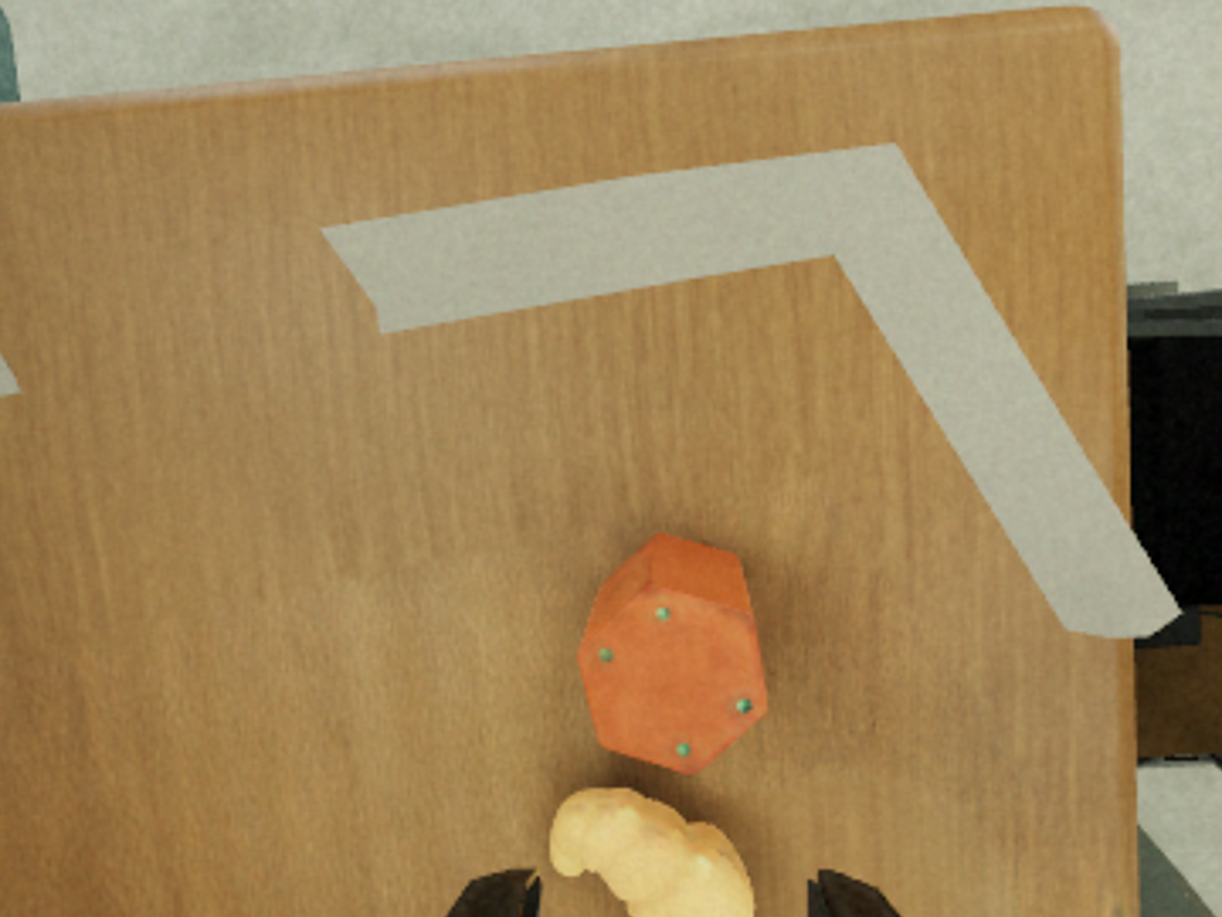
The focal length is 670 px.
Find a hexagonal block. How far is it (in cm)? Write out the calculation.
Location: (700, 633)
Edge pixels: (581, 669), (756, 640)
Size in the image = √((756 - 581)² + (669 - 640)²) = 177 px
Physical size ≈ 3.9 cm
Distance from the camera = focal length · physical size / size in the image = 670 · 3.9 / 177 = 14.8 cm
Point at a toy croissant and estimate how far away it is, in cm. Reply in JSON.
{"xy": [714, 894], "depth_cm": 16.2}
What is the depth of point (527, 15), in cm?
83.7
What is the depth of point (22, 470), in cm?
19.0
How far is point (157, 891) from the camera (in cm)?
19.8
